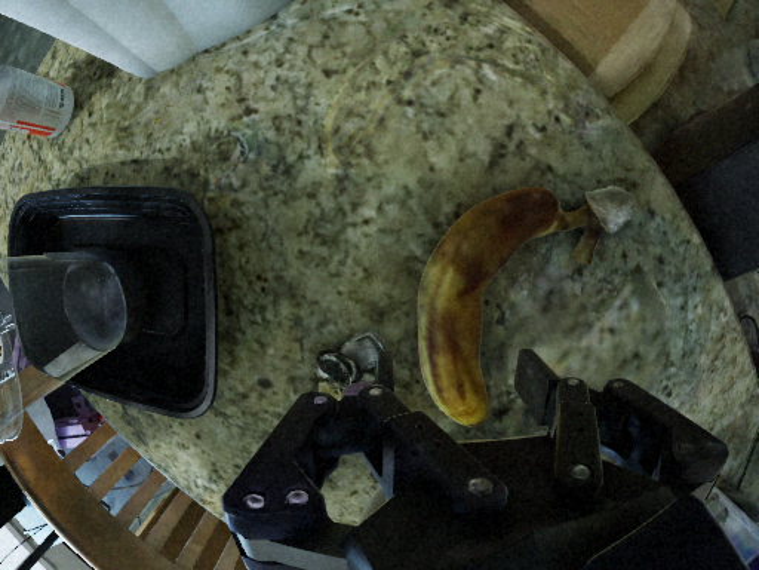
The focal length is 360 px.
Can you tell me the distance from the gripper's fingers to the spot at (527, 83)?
7.5 in
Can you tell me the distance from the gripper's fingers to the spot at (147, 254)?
8.7 in
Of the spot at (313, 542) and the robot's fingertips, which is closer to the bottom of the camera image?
the spot at (313, 542)
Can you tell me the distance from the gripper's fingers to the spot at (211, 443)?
8.5 in
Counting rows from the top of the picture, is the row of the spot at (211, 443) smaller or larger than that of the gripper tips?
larger
